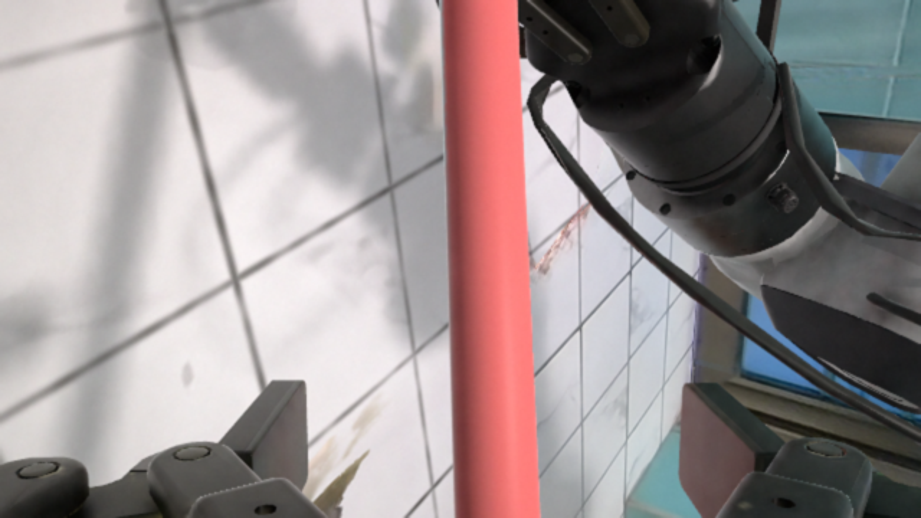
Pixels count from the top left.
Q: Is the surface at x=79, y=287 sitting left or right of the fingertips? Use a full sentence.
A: Relative to my fingers, the surface at x=79, y=287 is on my left.
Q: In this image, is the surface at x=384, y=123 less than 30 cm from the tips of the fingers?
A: no
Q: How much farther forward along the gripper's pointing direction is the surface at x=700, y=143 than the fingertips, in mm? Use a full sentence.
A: In the gripper's forward direction, the gap from the tips to the surface at x=700, y=143 measures 156 mm.
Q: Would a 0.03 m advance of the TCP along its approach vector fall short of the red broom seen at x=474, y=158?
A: yes
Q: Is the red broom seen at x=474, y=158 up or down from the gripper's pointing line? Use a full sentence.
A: For pointing at the red broom seen at x=474, y=158, the required vertical shift in gripper coordinates is up.
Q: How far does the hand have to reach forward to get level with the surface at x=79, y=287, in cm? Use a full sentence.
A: Depth-wise, along the approach, the surface at x=79, y=287 lies in front of the fingers by 21.0 cm.
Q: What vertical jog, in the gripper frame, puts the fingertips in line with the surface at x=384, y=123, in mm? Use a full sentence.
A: For the arm to point straight at the surface at x=384, y=123, its up/down shift in the tool frame is 74 mm up.
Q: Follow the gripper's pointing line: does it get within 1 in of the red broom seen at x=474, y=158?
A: no
